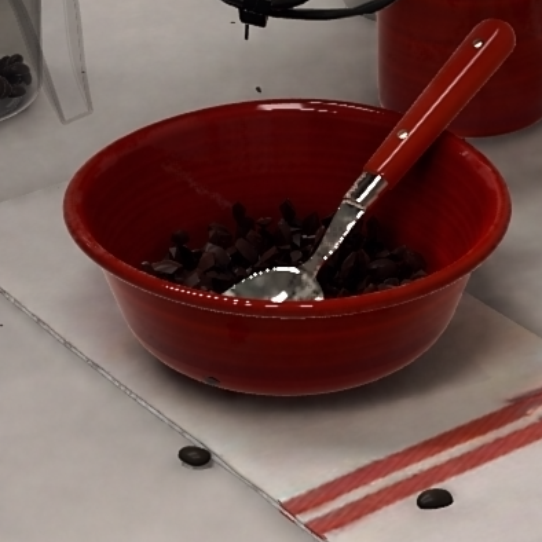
[request] What's the range from the camera to the red handled spoon at (x=473, y=62)?
[reply] 91.5 cm
[request] What's the range from the camera to point (x=35, y=296)?
[reply] 92.1 cm
[request] What's the range from the camera to point (x=212, y=101)?
[reply] 108.0 cm
[request] What's the range from the camera to point (x=468, y=15)?
[reply] 100.8 cm
[request] What's the range from the camera to point (x=161, y=398)?
[reply] 85.6 cm
